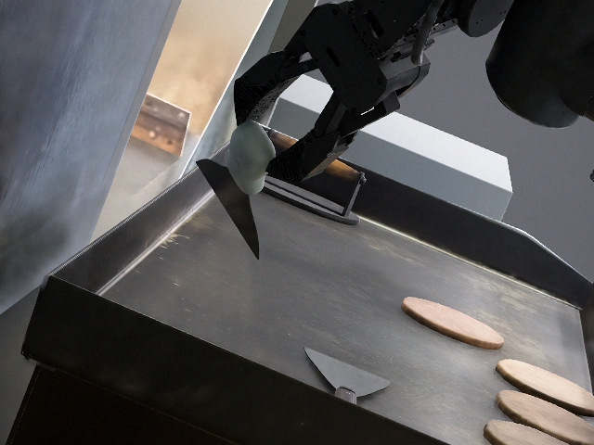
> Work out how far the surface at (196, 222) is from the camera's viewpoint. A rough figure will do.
Approximately 2.2 metres
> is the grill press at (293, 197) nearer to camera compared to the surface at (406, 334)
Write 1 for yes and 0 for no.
0
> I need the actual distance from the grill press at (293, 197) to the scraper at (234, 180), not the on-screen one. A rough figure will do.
Approximately 0.9 metres
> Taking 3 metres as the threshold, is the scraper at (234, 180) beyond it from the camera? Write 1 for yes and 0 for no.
0
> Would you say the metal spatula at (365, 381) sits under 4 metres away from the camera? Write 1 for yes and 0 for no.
1
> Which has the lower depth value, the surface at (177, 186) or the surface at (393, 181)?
The surface at (177, 186)
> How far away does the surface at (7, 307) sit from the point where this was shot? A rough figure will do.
Approximately 2.3 metres
